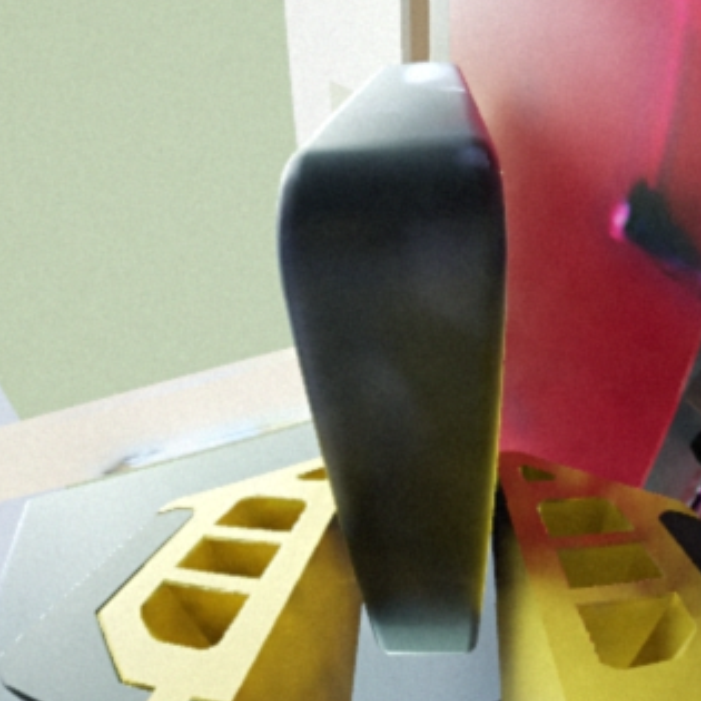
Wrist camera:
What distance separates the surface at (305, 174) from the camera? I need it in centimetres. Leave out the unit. 4.5
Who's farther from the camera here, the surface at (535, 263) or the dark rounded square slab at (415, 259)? surface at (535, 263)
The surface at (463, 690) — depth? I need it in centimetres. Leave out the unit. 13.0
